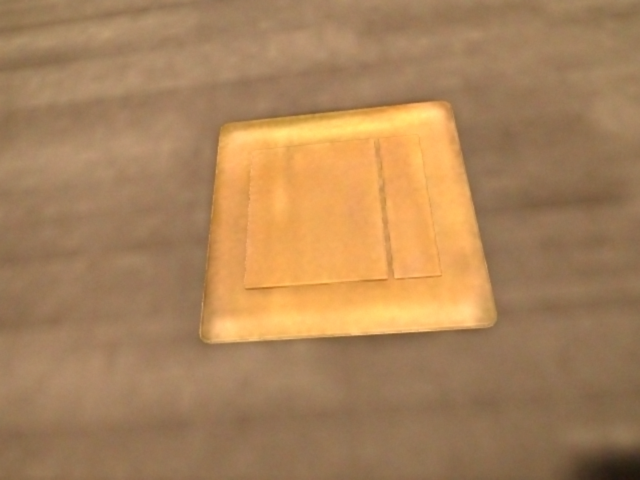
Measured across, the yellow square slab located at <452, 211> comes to 12 centimeters.
